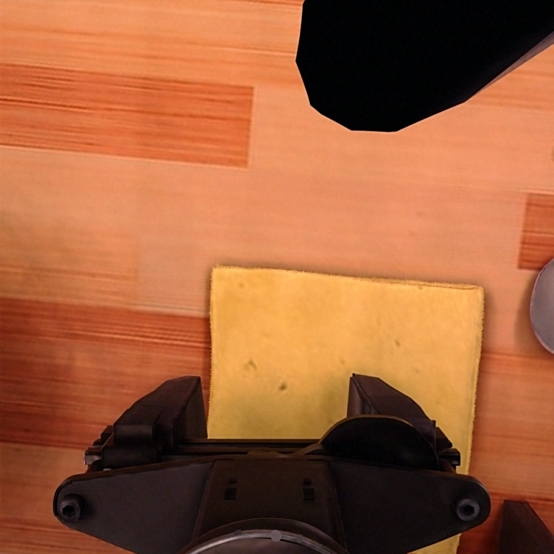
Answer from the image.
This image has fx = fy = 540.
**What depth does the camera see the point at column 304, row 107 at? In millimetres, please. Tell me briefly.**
206 mm or so.

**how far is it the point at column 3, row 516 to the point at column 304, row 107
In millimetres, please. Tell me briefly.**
Roughly 209 mm in a straight line.

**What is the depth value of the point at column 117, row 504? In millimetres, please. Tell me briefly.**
Close to 127 mm.

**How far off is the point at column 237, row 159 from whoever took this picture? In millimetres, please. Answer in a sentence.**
I'd estimate 209 mm.

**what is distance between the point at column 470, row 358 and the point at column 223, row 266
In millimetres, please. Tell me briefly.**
About 101 mm apart.

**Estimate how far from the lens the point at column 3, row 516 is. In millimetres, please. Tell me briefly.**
226 mm or so.

